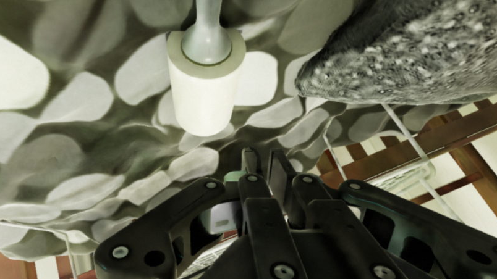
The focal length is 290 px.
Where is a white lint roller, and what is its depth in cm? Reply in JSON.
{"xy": [218, 61], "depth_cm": 21.4}
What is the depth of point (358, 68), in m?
0.277
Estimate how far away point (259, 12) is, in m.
0.219
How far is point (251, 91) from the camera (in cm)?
33.5
